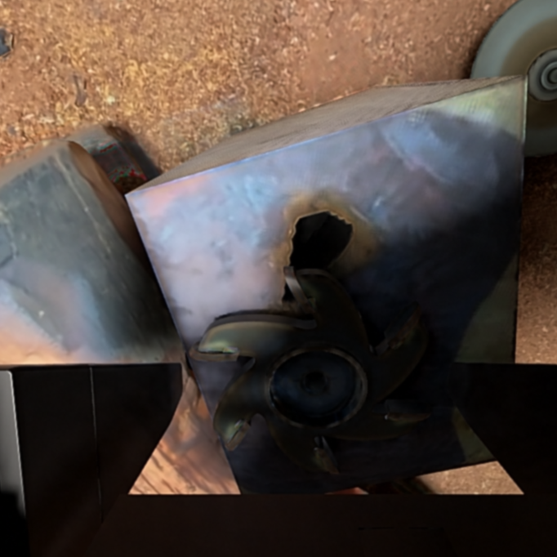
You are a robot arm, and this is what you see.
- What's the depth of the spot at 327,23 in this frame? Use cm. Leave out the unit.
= 29.8
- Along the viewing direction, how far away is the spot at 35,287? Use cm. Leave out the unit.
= 19.8
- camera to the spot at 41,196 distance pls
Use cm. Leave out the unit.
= 20.1
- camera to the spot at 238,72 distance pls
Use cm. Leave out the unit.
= 30.0
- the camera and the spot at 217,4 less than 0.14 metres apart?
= no
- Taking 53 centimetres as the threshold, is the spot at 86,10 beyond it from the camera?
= no
